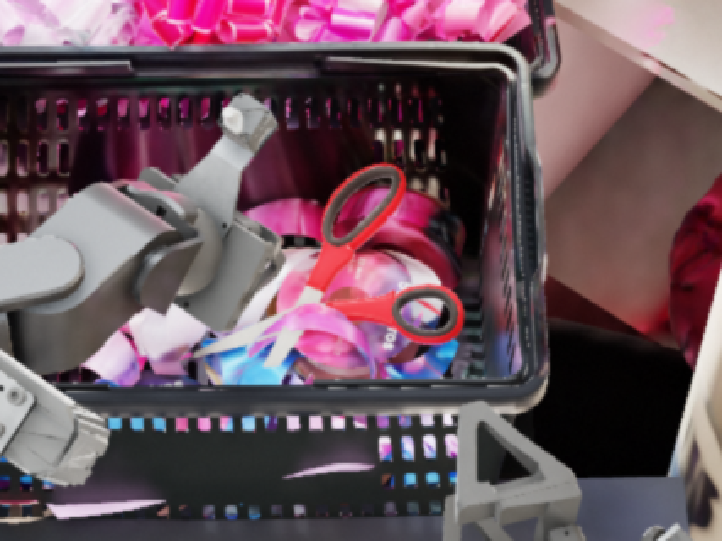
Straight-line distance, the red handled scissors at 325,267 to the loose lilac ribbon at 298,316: 0.04 m.
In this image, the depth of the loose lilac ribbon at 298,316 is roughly 1.84 m.
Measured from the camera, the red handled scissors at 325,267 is 1.86 m away.
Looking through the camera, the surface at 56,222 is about 1.52 m away.
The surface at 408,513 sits 1.83 m from the camera.
